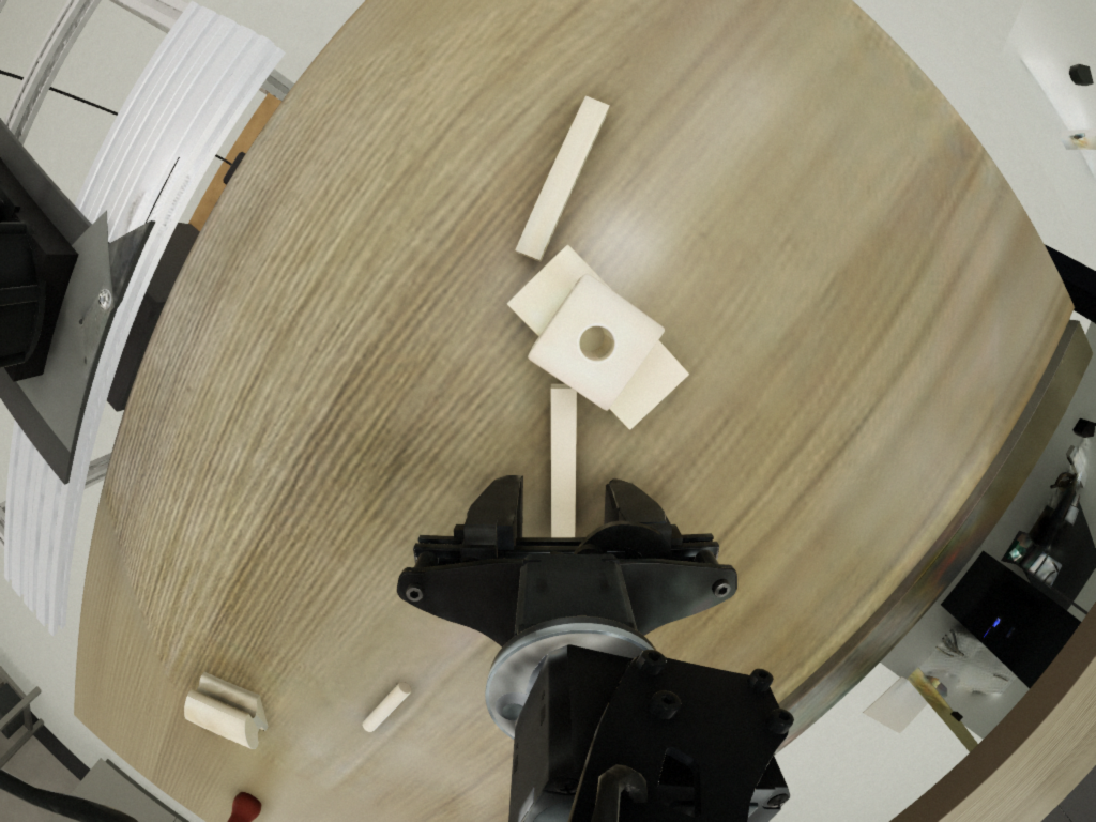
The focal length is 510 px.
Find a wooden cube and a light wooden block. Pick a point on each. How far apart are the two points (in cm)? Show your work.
Wooden cube: at (626, 346), depth: about 14.4 cm
Light wooden block: at (239, 717), depth: about 22.9 cm
Offset across the image: about 29.3 cm
Depth offset = 22.9 - 14.4 = 8.5 cm
Total distance = sqrt(offset across the image^2 + depth offset^2) = sqrt(29.3^2 + 8.5^2) = 30.5 cm
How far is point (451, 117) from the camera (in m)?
0.184
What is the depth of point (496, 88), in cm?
18.1
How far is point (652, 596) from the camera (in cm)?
14.1
